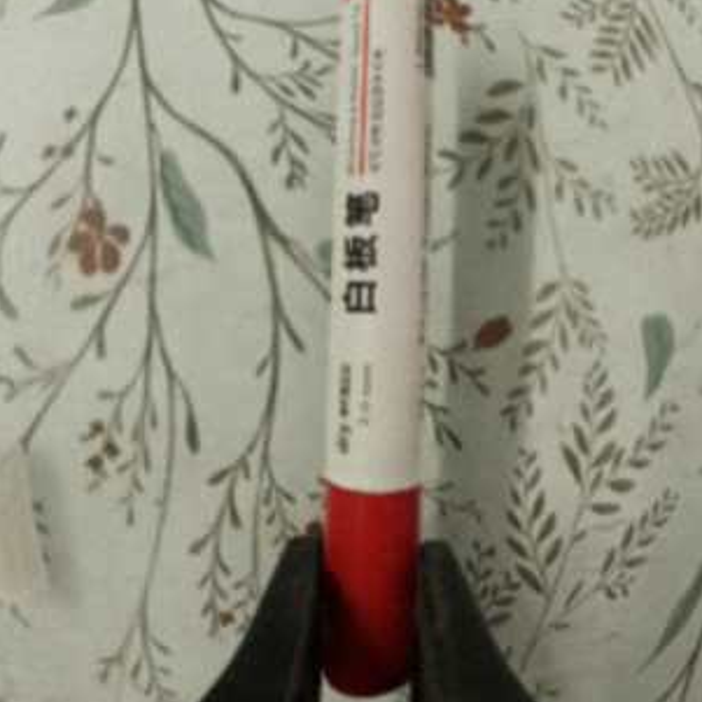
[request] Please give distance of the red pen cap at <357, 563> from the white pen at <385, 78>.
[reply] I get 7.5cm.
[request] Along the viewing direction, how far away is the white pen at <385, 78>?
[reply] It's 8.1cm away.
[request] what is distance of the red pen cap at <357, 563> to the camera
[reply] It's about 8.6cm away.
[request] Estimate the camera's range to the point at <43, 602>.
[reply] The point at <43, 602> sits about 12.6cm away.
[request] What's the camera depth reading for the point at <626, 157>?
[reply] About 13.8cm.
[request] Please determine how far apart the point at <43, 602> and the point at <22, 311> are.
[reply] Around 7.5cm.
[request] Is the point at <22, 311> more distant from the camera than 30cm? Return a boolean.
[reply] false
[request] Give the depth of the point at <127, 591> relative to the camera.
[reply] 12.8cm, roughly.
